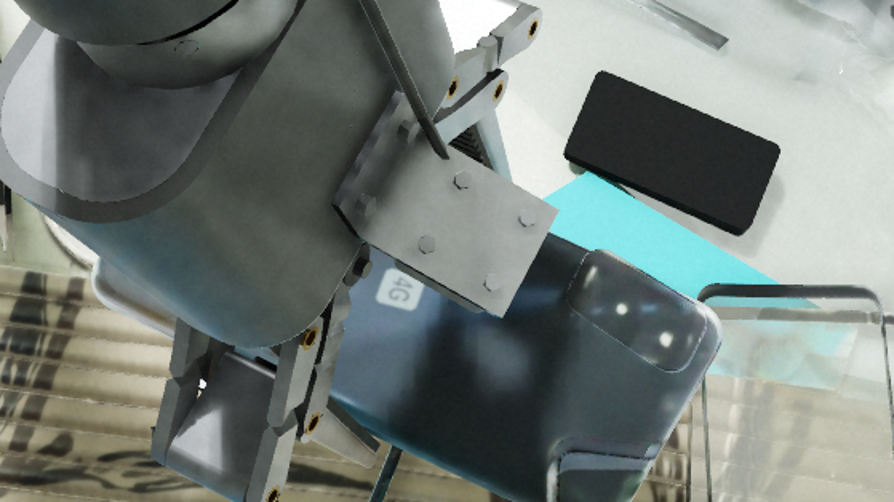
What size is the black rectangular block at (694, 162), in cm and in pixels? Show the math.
Physical span ≈ 7.2 cm
Opposite edges: (579, 113), (764, 192)
Apparent span = √((764 − 579)² + (192 − 113)²) = 201 px
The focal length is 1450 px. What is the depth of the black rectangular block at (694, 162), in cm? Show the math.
Distance from the camera = focal length × physical span ÷ apparent span = 1450 × 7.2 ÷ 201 = 51.9 cm
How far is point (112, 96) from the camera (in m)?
0.24
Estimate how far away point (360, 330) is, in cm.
41.2
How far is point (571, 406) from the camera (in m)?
0.41
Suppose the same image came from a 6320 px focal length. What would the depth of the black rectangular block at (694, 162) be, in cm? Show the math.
Distance from the camera = focal length × physical span ÷ apparent span = 6320 × 7.2 ÷ 201 = 226.4 cm
